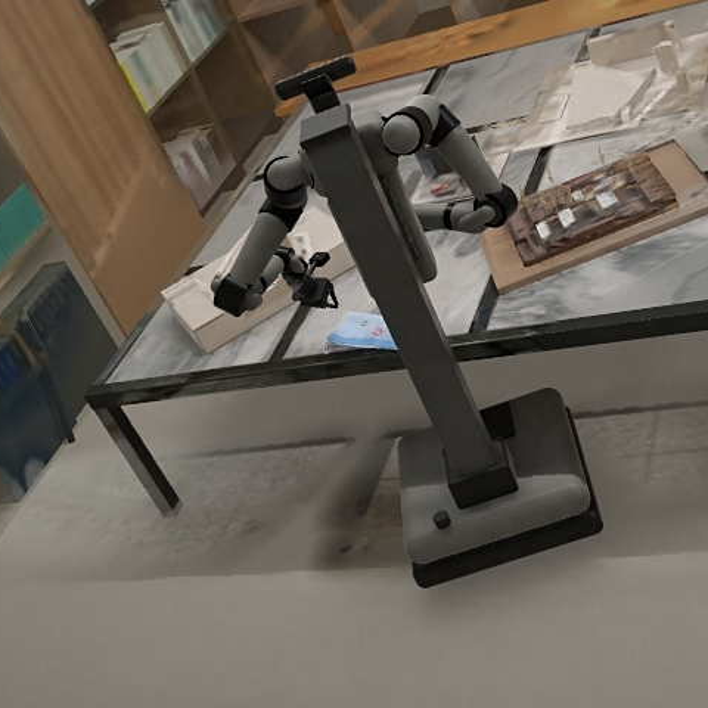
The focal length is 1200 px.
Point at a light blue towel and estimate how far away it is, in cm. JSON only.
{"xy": [347, 329], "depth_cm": 321.3}
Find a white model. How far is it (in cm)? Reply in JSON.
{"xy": [614, 89], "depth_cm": 373.6}
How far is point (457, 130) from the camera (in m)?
2.70
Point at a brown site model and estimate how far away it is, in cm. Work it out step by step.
Position in the image: (663, 180)
Edge pixels: (482, 247), (696, 163)
Size in the image = √((696 - 482)² + (247 - 163)²) = 230 px
True size ≈ 61.8 cm
Distance from the camera = focal length · true size / size in the image = 1200 · 61.8 / 230 = 322.4 cm
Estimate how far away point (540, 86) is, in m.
4.07
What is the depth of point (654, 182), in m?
3.17
